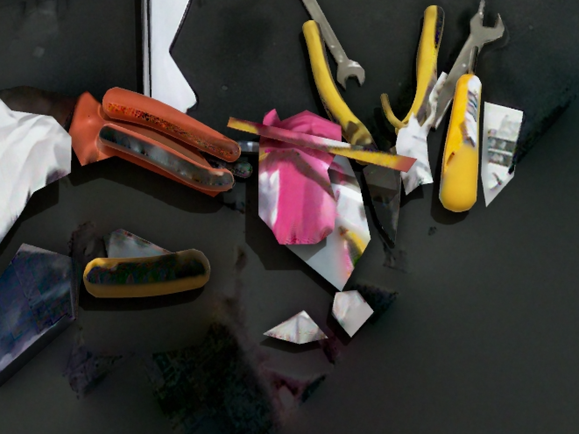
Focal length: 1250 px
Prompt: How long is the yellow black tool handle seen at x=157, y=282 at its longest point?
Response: 9 cm.

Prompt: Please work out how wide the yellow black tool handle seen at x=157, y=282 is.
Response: 3 cm.

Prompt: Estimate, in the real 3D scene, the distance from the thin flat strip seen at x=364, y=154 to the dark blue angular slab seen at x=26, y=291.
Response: 27 cm.

